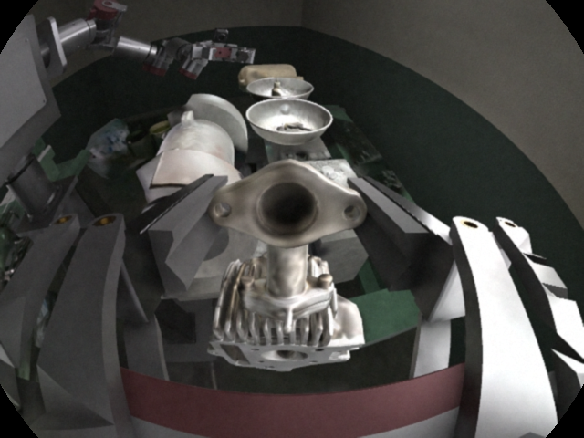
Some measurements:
Camera distance of the bowl at (270, 118)?
A. 107 mm
B. 217 mm
C. 437 mm
D. 881 mm
D.
How far does the camera sit from the plastic jerry can at (247, 72)?
A. 1043 mm
B. 327 mm
C. 583 mm
A.
Depth of the surface at (286, 175) from the viewer?
A. 17 mm
B. 38 mm
C. 180 mm
D. 82 mm
D.
From the camera's point of view, is the surface at (397, 89) or the surface at (536, 157) farther away?
A. the surface at (397, 89)
B. the surface at (536, 157)
A.
Give the 3D distance separating the plastic jerry can at (247, 72) and the bowl at (270, 118).
A. 426 mm
B. 259 mm
A.
